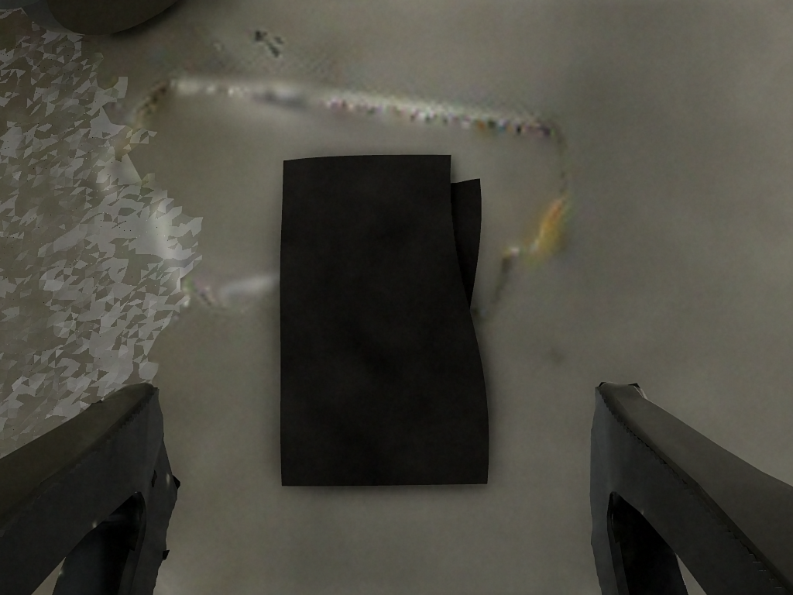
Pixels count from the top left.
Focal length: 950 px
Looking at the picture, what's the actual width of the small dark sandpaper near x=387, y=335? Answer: 1.3 inches
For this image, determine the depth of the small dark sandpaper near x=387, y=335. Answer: 6.6 inches
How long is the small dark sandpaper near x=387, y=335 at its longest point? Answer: 2.4 inches
